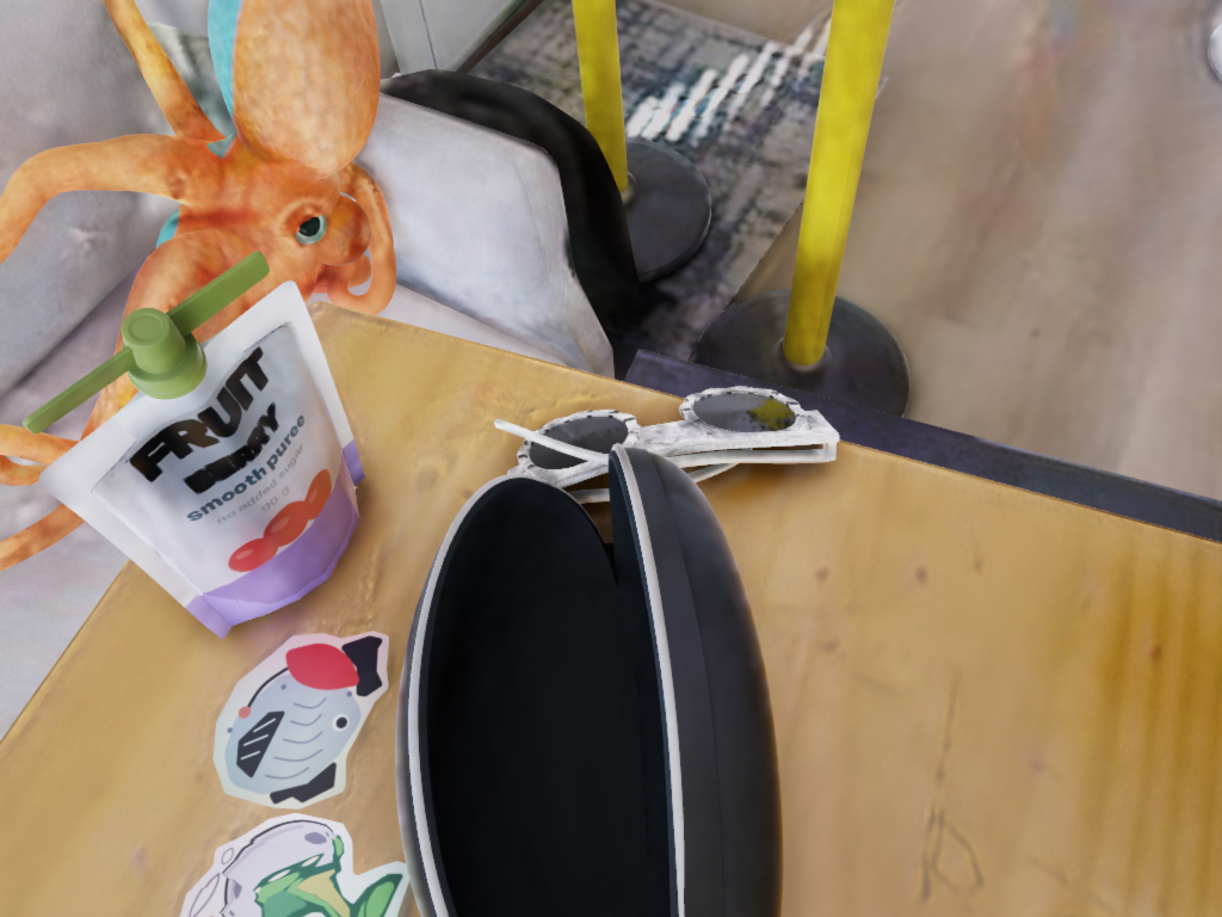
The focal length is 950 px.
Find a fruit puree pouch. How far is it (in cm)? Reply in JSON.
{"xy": [271, 529], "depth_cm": 29.3}
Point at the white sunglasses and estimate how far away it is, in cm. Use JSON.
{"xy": [539, 456], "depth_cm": 33.2}
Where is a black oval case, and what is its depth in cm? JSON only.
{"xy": [545, 656], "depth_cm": 30.1}
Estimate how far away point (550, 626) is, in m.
0.307
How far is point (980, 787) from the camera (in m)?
0.279
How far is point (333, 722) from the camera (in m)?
0.302
